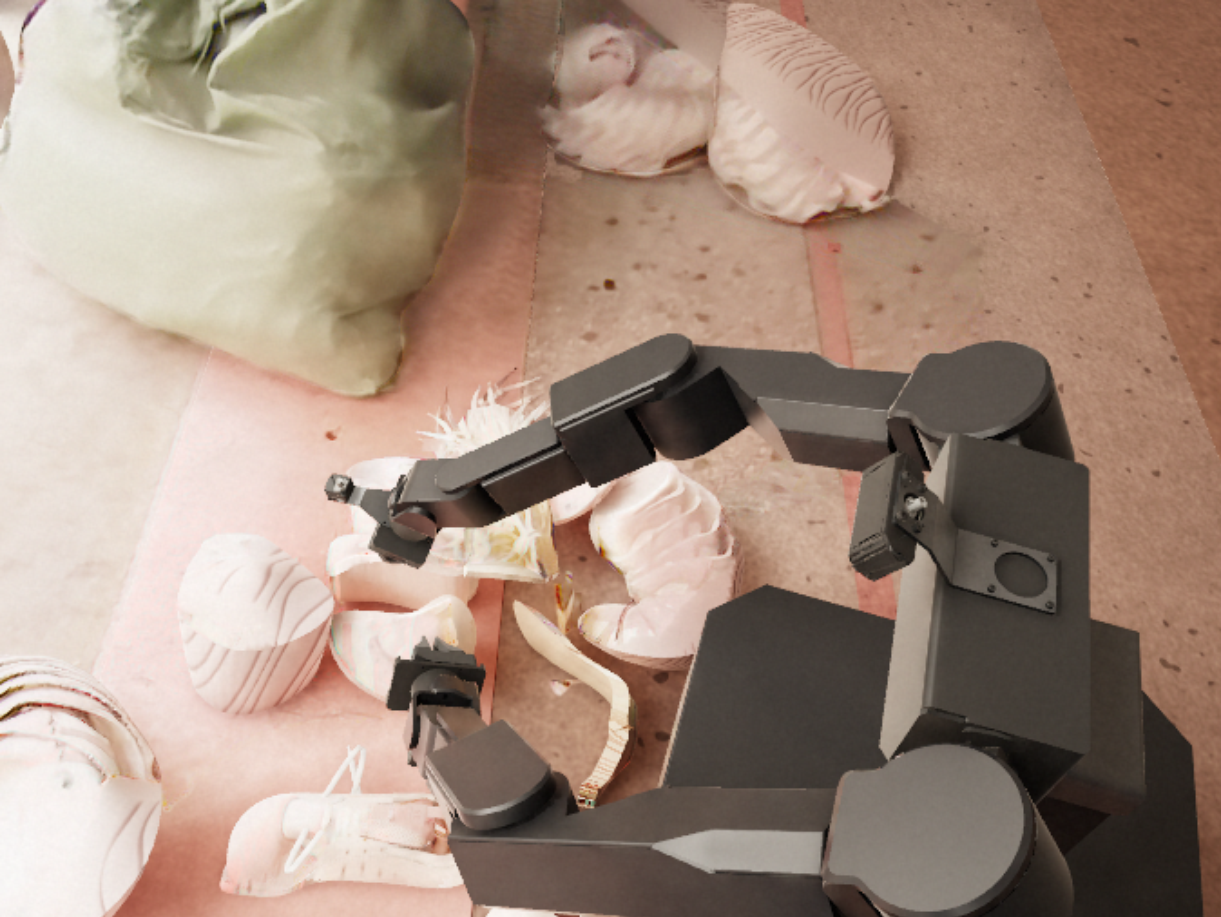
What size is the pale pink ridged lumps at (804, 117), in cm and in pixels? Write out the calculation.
Real size: about 39.9 cm
Opposite edges: (714, 102), (894, 133)
Apparent size = sqrt((894 - 714)^2 + (133 - 102)^2) = 183 px
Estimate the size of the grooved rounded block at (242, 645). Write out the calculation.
Real size: about 22.2 cm
Opposite edges: (221, 711), (276, 545)
Apparent size = sqrt((276 - 221)^2 + (711 - 545)^2) = 175 px
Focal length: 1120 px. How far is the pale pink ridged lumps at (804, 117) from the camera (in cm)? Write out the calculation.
Distance = focal length * real size / apparent size = 1120 * 39.9 / 183 = 244.2 cm
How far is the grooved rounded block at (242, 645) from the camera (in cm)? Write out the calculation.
Distance = focal length * real size / apparent size = 1120 * 22.2 / 175 = 142.1 cm
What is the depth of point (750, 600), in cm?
136.9
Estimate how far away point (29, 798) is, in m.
1.154
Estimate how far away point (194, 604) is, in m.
1.314
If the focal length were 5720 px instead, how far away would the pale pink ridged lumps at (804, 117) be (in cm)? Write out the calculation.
Distance = focal length * real size / apparent size = 5720 * 39.9 / 183 = 1247.1 cm
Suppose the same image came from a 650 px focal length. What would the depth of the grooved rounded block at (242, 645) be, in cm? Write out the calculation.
Distance = focal length * real size / apparent size = 650 * 22.2 / 175 = 82.5 cm
